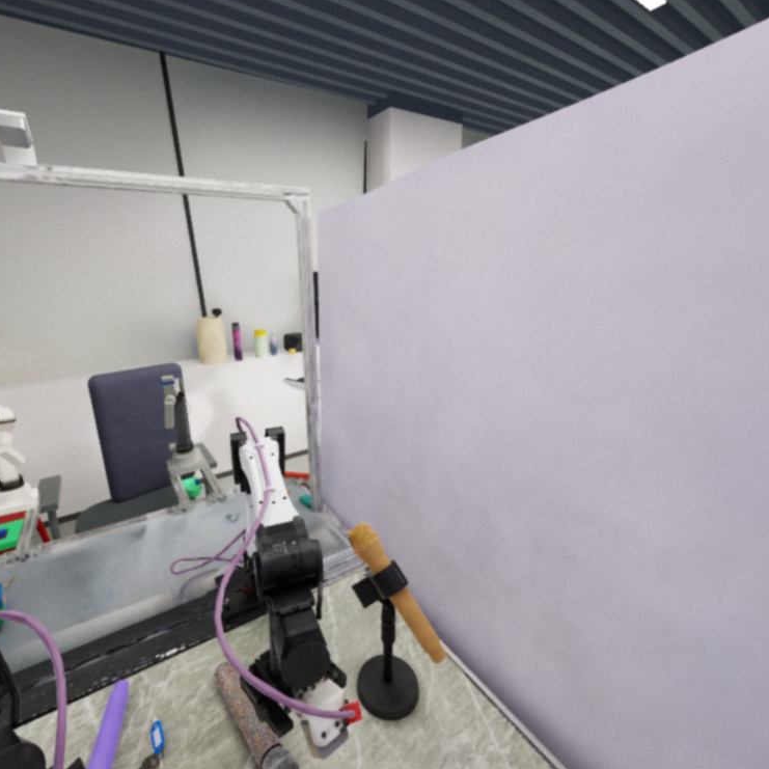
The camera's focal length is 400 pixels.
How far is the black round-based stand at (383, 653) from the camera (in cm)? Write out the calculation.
Actual size ≈ 25.5 cm
Edge pixels: (376, 574), (390, 721)
Size in the image = √((390 - 376)² + (721 - 574)²) = 148 px
Distance from the camera = focal length · actual size / size in the image = 400 · 25.5 / 148 = 68.9 cm
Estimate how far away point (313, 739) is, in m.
0.445
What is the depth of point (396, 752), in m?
0.621
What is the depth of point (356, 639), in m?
0.815
